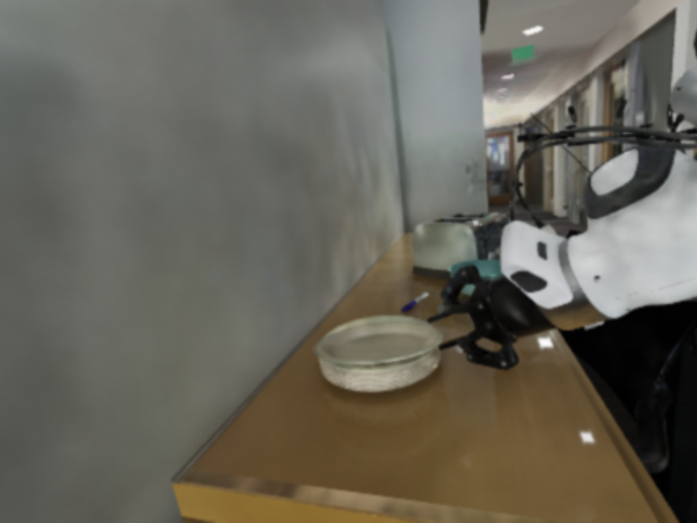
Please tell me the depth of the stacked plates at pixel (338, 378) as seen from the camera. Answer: About 56.6 centimeters
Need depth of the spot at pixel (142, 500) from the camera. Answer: About 44.4 centimeters
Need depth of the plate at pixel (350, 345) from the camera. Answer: About 63.8 centimeters
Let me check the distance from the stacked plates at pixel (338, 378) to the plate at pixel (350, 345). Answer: About 8.3 centimeters
